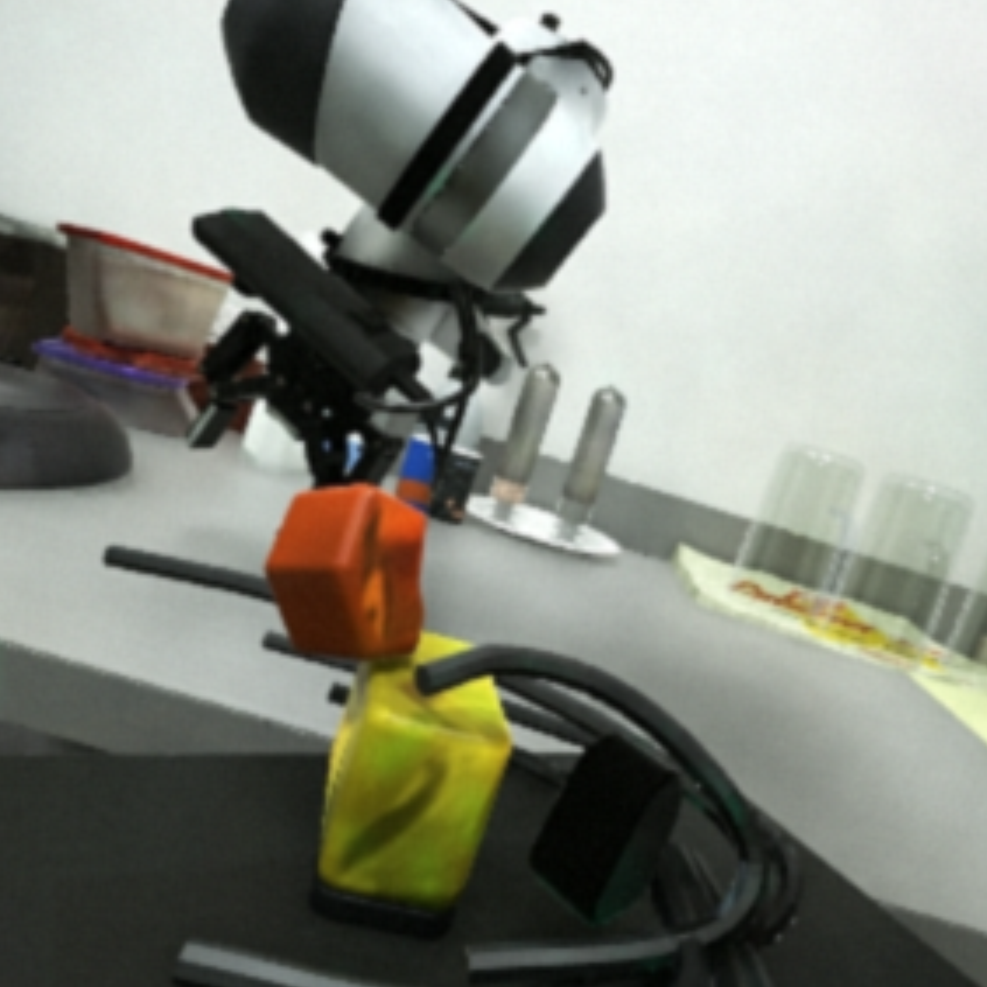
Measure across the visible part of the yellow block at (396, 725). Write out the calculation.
Actual span ≈ 10.9 cm
Endpoints: (364, 483), (426, 941)
Span in the image = √((426 - 364)² + (941 - 483)²) = 462 px
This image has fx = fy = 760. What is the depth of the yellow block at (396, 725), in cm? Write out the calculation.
Distance = focal length × actual span / span in the image = 760 × 10.9 / 462 = 17.9 cm
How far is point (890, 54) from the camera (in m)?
1.059
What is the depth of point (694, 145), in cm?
107.5
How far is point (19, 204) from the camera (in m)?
1.085
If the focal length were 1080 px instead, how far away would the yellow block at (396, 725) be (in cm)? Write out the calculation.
Distance = focal length × actual span / span in the image = 1080 × 10.9 / 462 = 25.5 cm
